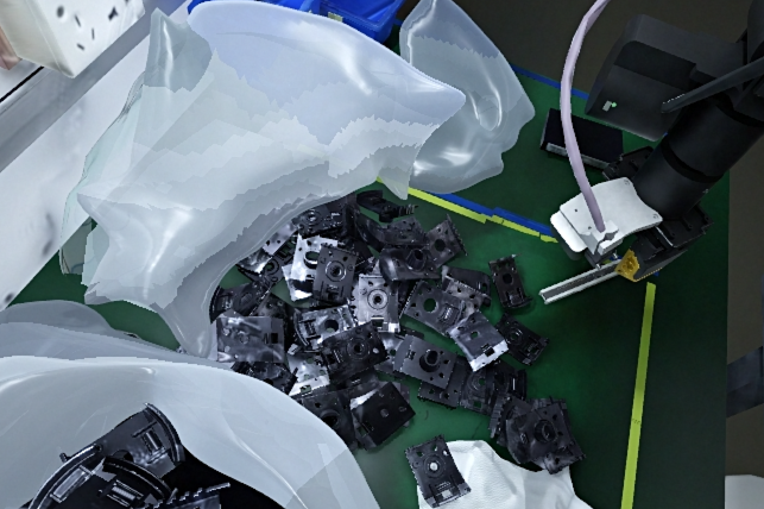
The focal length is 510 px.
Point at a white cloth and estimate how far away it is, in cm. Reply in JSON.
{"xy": [502, 497], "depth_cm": 42.9}
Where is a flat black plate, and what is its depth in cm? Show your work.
Location: (542, 343)
Edges: (496, 324), (540, 354)
Size in pixels = √((540 − 496)² + (354 − 324)²) = 53 px
Physical size ≈ 5.2 cm
Distance from the camera = focal length × physical size ÷ size in pixels = 510 × 5.2 ÷ 53 = 50.0 cm
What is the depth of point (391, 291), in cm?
47.8
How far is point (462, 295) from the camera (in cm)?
50.3
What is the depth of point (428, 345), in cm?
47.5
